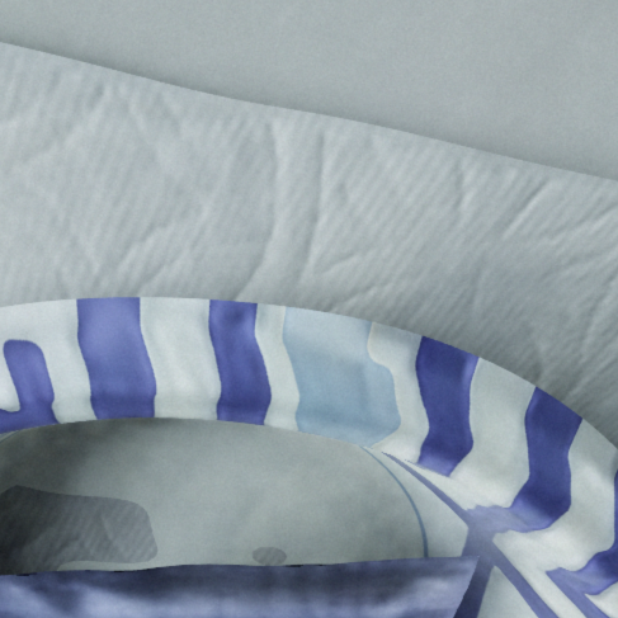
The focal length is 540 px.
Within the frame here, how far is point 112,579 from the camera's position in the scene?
6.0 cm

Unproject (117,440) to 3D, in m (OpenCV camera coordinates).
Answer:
(-0.034, 0.023, 0.088)

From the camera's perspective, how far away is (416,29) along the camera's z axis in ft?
0.261

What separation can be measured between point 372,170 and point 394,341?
0.117 ft

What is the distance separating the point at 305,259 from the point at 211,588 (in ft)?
0.160

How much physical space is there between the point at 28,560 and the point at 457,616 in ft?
0.284

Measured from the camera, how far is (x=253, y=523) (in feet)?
0.326

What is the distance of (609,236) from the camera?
3.63 inches

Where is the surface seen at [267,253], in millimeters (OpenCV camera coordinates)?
(-7, -7, 83)

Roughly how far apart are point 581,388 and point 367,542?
47mm

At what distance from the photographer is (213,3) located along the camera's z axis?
74mm

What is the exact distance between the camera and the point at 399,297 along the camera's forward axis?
8.9 centimetres

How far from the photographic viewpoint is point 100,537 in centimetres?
9.4

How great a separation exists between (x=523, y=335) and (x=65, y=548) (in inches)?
3.61

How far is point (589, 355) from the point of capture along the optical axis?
0.327ft

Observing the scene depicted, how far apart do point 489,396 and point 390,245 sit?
3.5 centimetres

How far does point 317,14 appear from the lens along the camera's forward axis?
7.7 centimetres

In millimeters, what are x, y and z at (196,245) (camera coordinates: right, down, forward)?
(-17, -8, 80)
